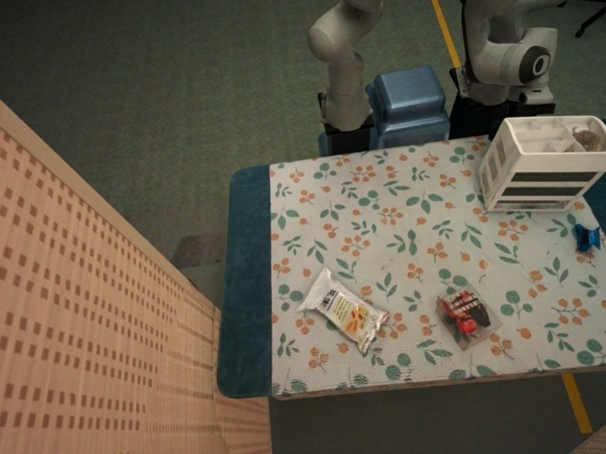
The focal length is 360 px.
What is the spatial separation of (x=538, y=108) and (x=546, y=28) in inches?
7.44

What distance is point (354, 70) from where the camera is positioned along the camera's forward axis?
1.044 metres

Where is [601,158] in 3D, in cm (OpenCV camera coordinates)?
(67.7, -15.6, 80.6)

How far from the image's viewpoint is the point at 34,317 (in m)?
0.406

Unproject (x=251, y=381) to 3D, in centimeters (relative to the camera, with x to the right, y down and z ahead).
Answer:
(-12.6, 38.2, 87.8)

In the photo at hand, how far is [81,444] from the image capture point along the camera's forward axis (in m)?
0.433

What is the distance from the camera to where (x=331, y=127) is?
1.244 meters

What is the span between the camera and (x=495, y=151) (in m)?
0.970

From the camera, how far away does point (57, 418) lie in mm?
406

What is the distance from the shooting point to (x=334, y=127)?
1242 mm

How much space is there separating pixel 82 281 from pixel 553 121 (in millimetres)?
1098

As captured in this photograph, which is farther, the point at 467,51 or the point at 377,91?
the point at 377,91

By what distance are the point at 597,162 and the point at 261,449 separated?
4.311 ft

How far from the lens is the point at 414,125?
128.8cm

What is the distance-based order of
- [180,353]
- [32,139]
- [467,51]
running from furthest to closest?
[467,51] > [180,353] > [32,139]

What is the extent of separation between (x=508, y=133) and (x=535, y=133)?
65mm

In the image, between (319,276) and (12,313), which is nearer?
(12,313)
